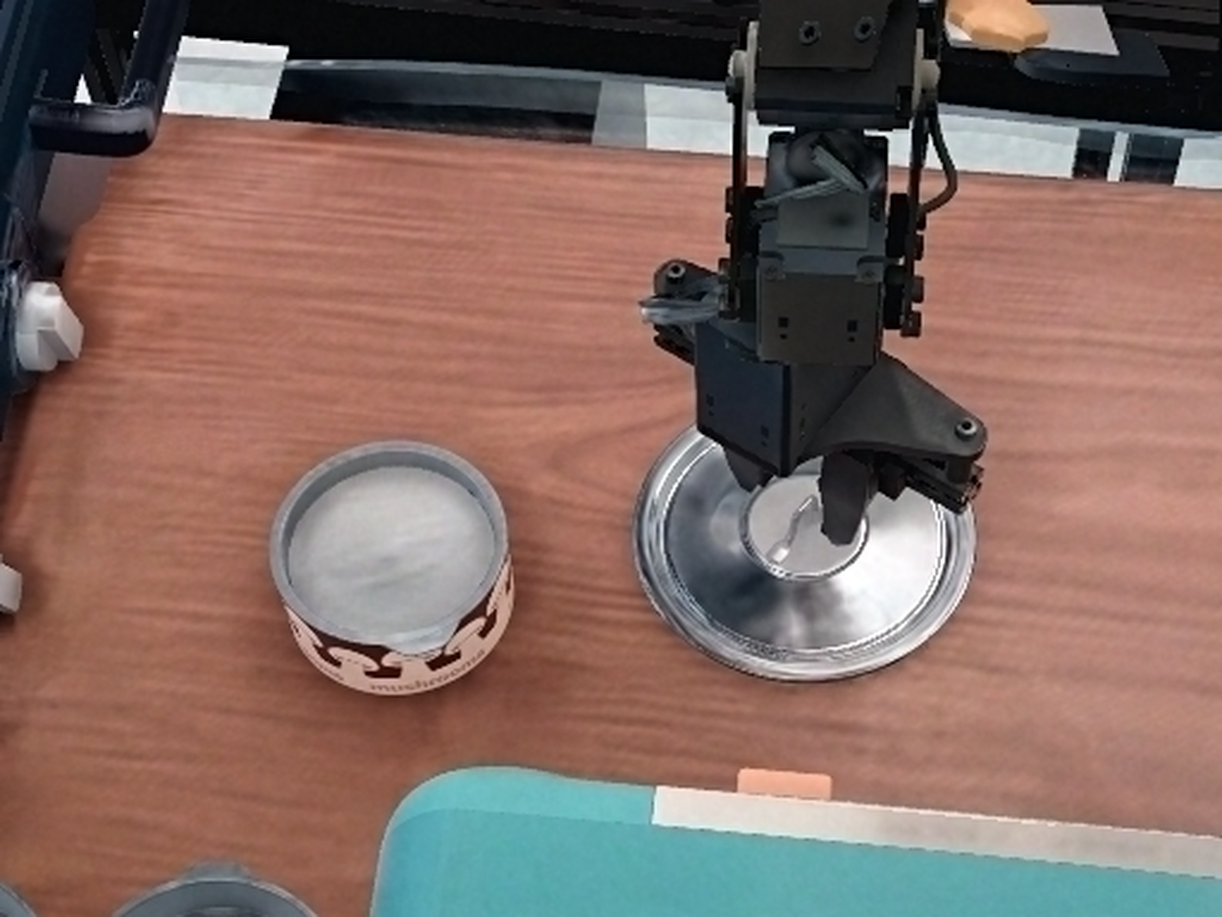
[request] For a two-finger grasp, how wide is the round container @ 356,574? Give it in inches. Digits only.
[reply] 2.6
